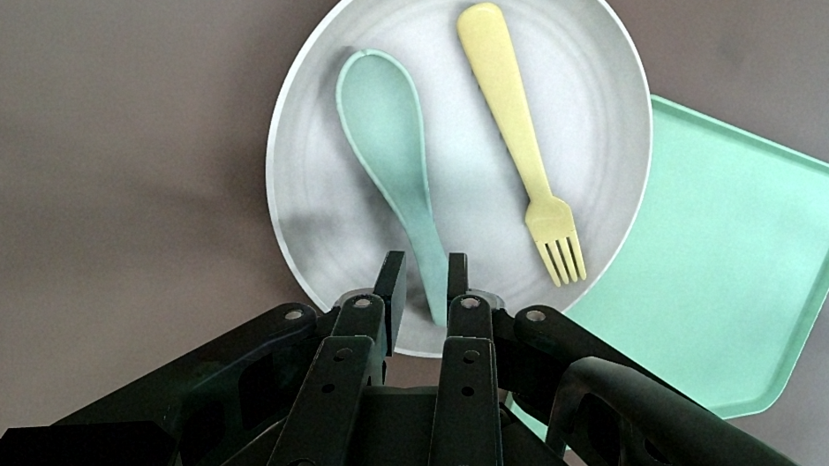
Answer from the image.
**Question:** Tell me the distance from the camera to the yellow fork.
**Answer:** The yellow fork sits 19.9 centimetres from the camera.

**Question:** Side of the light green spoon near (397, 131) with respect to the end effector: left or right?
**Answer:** To grasp the light green spoon, the jaws have to slide left.

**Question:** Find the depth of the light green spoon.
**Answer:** The light green spoon is at a depth of 19.4 centimetres.

